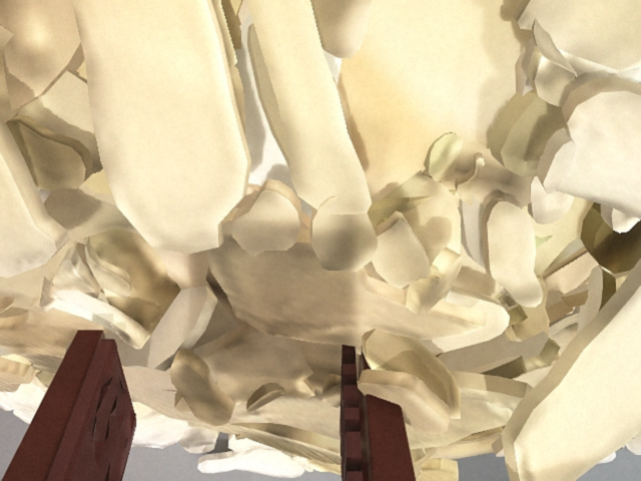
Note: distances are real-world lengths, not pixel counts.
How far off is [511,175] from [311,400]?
0.201ft

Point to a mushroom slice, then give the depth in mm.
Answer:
(226,378), 114 mm

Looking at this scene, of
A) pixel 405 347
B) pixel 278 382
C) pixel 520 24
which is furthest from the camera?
pixel 278 382

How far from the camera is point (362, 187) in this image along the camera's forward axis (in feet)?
0.249

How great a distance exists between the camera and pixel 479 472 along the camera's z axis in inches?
10.85

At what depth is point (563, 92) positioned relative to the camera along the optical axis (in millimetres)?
77

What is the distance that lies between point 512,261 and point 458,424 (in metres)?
0.035

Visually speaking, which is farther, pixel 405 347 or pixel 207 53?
pixel 405 347

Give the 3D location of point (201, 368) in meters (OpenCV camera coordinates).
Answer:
(-0.019, 0.021, 0.105)

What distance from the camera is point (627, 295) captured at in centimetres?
9.0

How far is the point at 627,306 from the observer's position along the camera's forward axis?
3.50 inches

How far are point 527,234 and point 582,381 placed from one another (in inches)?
0.85

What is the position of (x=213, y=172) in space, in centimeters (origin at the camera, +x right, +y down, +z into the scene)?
(-1.2, -0.8, 7.3)

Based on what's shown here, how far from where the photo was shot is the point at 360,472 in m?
0.081

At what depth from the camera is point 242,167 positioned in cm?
7.3

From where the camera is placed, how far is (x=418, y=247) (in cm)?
8.1

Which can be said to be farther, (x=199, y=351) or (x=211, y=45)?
(x=199, y=351)

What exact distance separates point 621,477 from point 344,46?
0.268m
